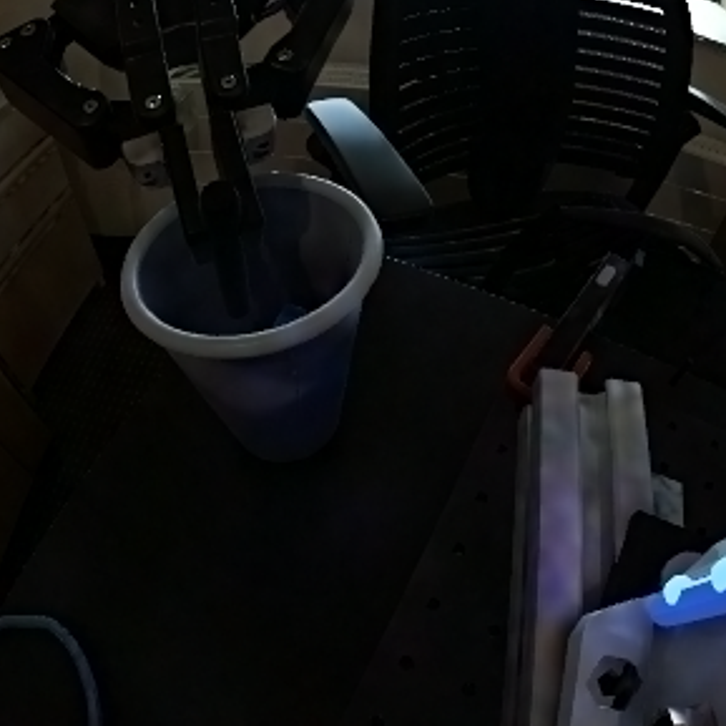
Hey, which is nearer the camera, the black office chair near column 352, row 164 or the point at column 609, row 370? The point at column 609, row 370
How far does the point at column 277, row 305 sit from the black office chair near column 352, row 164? 234mm
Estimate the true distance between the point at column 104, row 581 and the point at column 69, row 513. 40mm
